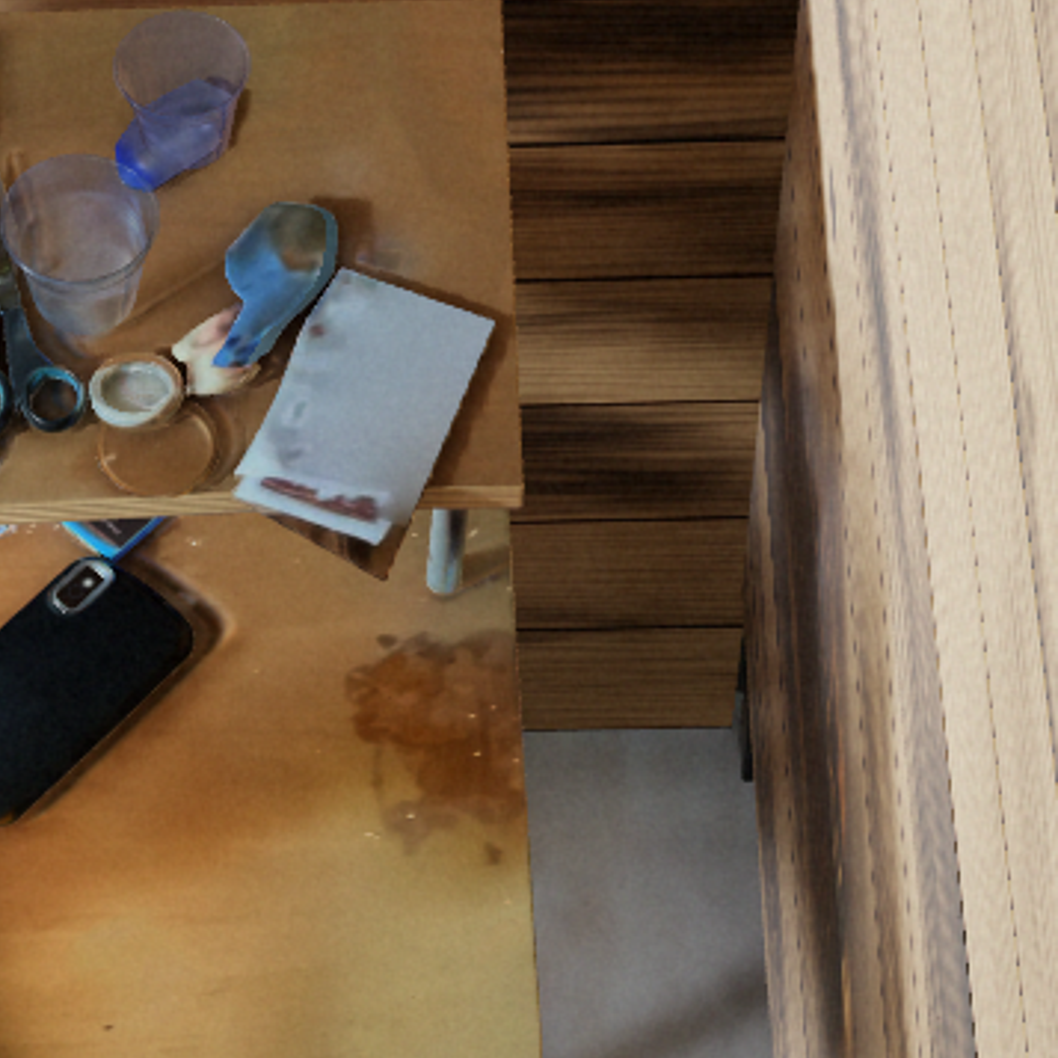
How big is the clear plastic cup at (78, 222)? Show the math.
Actual span ≈ 8.4 cm
Endpoints: (45, 319), (102, 157)
Apparent span = √((102 − 45)² + (319 − 157)²) = 172 px
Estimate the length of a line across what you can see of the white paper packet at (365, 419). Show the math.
Actual span ≈ 8.6 cm
Endpoints: (282, 383), (441, 452)
Apparent span = √((441 − 282)² + (452 − 383)²) = 173 px
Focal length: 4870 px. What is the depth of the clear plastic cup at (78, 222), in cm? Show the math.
Depth = focal length × actual span / apparent span = 4870 × 8.4 / 172 = 237.8 cm
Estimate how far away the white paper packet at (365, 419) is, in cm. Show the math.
Depth = focal length × actual span / apparent span = 4870 × 8.6 / 173 = 242.1 cm
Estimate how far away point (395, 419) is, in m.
2.342
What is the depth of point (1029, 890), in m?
1.753
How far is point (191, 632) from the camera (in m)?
2.469
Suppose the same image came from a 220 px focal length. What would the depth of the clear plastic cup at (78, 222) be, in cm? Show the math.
Depth = focal length × actual span / apparent span = 220 × 8.4 / 172 = 10.7 cm
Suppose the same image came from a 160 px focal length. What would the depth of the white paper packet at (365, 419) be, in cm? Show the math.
Depth = focal length × actual span / apparent span = 160 × 8.6 / 173 = 8.0 cm
